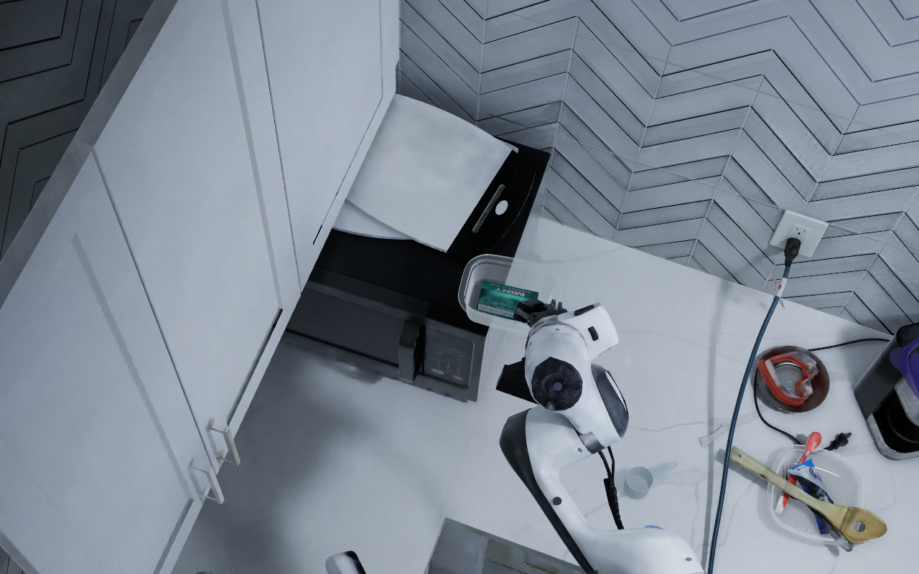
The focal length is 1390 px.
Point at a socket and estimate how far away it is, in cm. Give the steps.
Pixel: (808, 234)
Edges: (777, 226), (819, 240)
Span in pixels = sqrt((819 - 777)^2 + (240 - 226)^2) = 44 px
True span: about 7.7 cm
Distance from the camera = focal length * true span / span in pixels = 1390 * 7.7 / 44 = 243.2 cm
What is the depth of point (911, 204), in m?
2.27
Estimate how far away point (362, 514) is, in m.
2.45
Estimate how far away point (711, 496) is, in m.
2.48
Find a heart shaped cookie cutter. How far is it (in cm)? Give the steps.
Pixel: (803, 362)
Edges: (769, 388), (816, 363)
Span in pixels = sqrt((816 - 769)^2 + (388 - 363)^2) = 53 px
True span: about 10.1 cm
Distance from the camera = focal length * true span / span in pixels = 1390 * 10.1 / 53 = 264.9 cm
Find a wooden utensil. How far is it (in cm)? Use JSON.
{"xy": [867, 518], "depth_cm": 242.1}
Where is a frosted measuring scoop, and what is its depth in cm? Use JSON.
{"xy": [641, 484], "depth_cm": 248.8}
